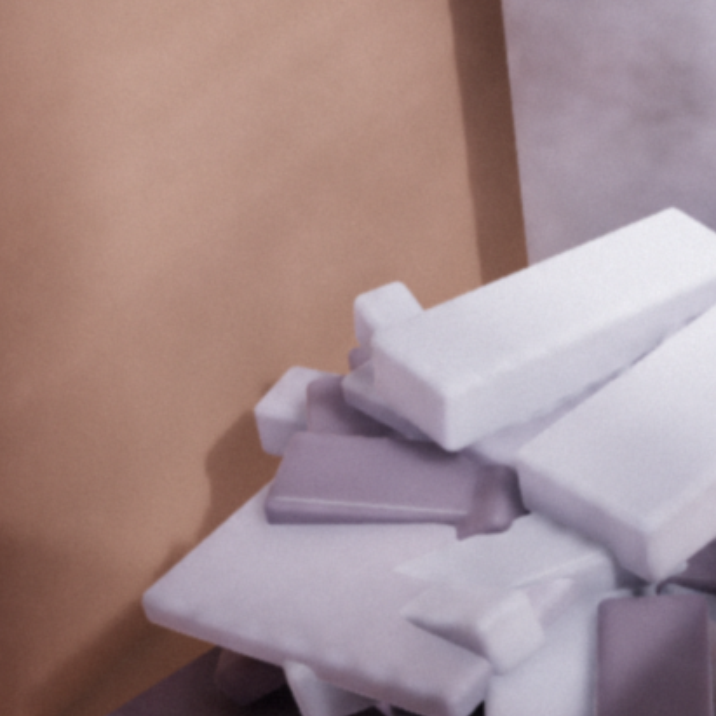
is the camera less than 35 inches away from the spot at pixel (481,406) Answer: yes
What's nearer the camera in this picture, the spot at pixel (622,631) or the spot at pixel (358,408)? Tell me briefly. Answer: Going with the spot at pixel (622,631).
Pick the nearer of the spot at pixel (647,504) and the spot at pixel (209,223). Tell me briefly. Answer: the spot at pixel (647,504)
